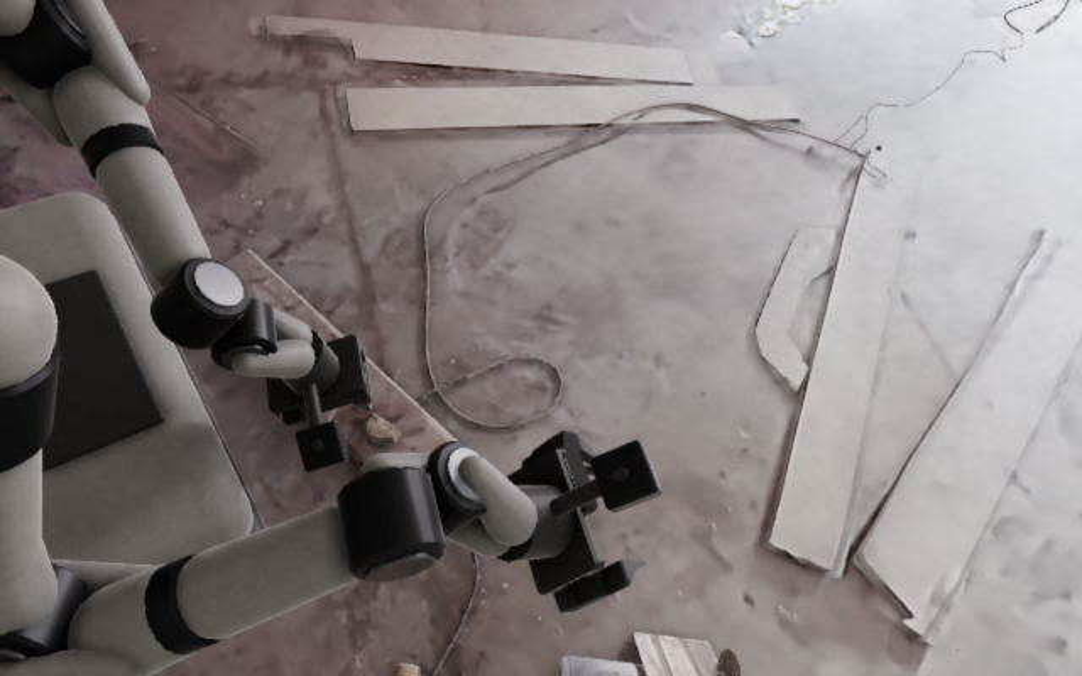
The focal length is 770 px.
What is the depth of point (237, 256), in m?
1.073
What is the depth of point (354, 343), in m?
0.823
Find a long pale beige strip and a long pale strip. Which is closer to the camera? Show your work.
Long pale beige strip: at (595, 109), depth ≈ 137.9 cm
Long pale strip: at (905, 551), depth ≈ 106.3 cm
Compare the depths: 106.3 < 137.9
Closer to the camera: long pale strip
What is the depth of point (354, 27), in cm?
135.2
